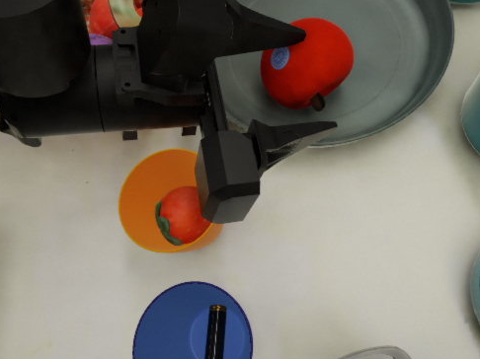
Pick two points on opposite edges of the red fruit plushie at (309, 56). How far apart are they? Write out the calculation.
Real span ≈ 8.1 cm
Opposite edges: (276, 102), (334, 23)
Span in the image = sqrt((334 - 276)^2 + (102 - 23)^2) = 98 px
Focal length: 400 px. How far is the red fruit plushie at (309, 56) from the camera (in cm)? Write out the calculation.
Distance from the camera = focal length * real span / span in the image = 400 * 8.1 / 98 = 33.1 cm
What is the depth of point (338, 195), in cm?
35.0
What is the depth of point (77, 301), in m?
0.350
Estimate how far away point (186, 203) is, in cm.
31.2
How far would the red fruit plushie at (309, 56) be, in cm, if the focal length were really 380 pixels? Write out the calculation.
Distance from the camera = focal length * real span / span in the image = 380 * 8.1 / 98 = 31.4 cm
